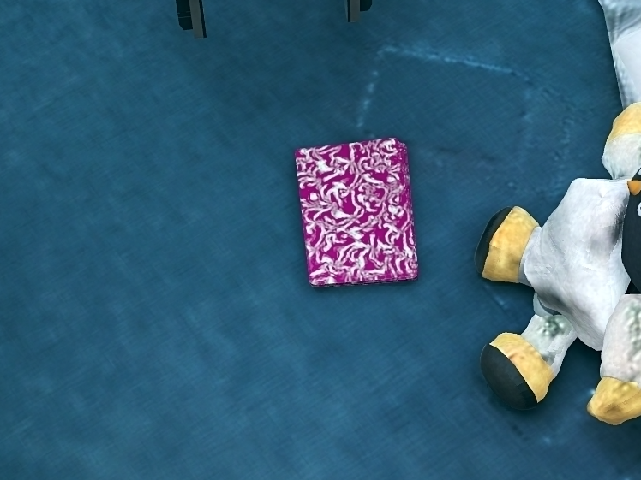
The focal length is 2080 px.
How far back from the lens is the pink patterned box seen at <336, 186> (meters)?
=> 1.122 m from the camera.
How far back from the lens is the spot at <178, 264> (meters)?
=> 1.105 m from the camera.
How far back from the lens is the spot at <369, 122> (meters)?
=> 1.149 m from the camera.
